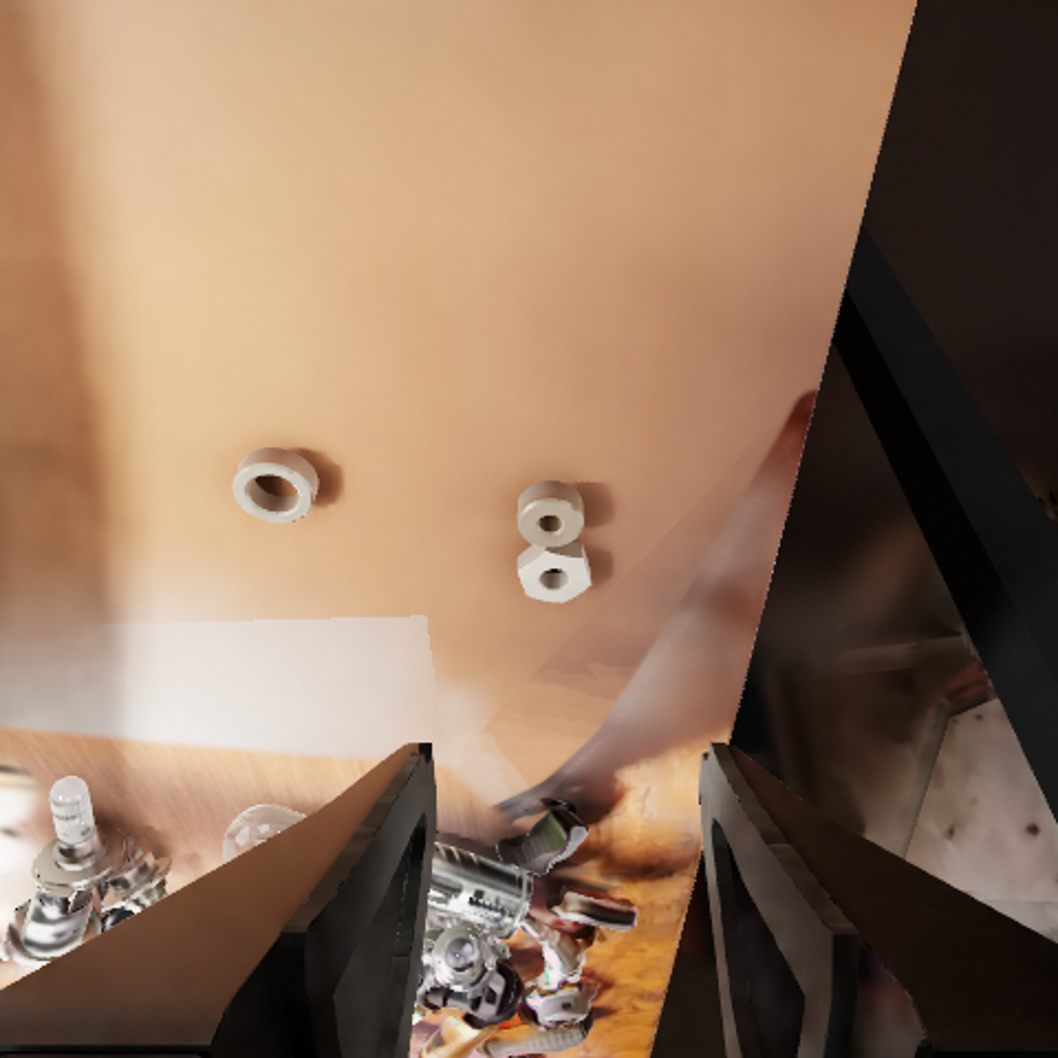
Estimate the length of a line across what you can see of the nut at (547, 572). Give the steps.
Physical span ≈ 2.0 cm
Opposite edges: (518, 574), (590, 570)
Span in the image = √((590 - 518)² + (574 - 570)²) = 72 px
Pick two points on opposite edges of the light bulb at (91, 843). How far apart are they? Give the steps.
Physical span ≈ 2.6 cm
Opposite edges: (57, 835), (127, 853)
Span in the image = √((127 - 57)² + (853 - 835)²) = 72 px
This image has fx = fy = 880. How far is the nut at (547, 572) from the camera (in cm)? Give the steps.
Depth = focal length · physical span / span in the image = 880 · 2.0 / 72 = 24.4 cm
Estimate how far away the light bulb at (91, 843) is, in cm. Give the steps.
Depth = focal length · physical span / span in the image = 880 · 2.6 / 72 = 31.8 cm
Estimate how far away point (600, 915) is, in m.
0.35
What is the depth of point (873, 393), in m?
0.76
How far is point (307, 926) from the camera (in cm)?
8.2
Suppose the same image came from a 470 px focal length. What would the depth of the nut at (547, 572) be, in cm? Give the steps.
Depth = focal length · physical span / span in the image = 470 · 2.0 / 72 = 13.1 cm
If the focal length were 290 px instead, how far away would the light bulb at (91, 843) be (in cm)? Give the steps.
Depth = focal length · physical span / span in the image = 290 · 2.6 / 72 = 10.5 cm
